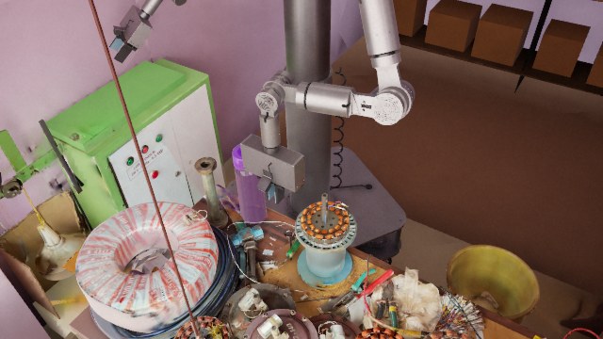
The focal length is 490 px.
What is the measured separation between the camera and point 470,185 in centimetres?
260.6

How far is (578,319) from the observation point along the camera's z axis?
2018 millimetres

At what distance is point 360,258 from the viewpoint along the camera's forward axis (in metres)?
1.358

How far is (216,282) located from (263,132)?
0.400 m

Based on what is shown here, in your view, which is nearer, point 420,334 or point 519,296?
point 420,334

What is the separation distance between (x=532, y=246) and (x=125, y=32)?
1.962m

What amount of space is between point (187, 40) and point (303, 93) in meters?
1.324

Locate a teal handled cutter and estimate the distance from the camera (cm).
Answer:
(350, 293), 126.0 cm

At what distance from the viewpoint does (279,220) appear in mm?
1468

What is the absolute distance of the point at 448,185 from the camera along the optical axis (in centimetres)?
261.0

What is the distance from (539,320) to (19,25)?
7.168 ft

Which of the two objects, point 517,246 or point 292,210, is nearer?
point 292,210

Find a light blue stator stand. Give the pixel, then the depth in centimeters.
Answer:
(324, 275), 129.1 centimeters

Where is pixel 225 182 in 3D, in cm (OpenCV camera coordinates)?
(-35.7, 6.0, 232.6)

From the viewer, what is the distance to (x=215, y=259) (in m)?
1.189

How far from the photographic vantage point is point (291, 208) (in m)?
1.933

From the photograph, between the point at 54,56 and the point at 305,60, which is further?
the point at 54,56

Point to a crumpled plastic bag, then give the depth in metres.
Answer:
(426,299), 1.226 metres

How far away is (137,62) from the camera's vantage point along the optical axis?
198.4 cm

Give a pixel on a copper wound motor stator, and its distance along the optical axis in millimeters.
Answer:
[324, 219], 1201 millimeters

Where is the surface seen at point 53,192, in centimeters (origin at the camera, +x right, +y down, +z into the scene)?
(-93.2, 8.7, 185.3)
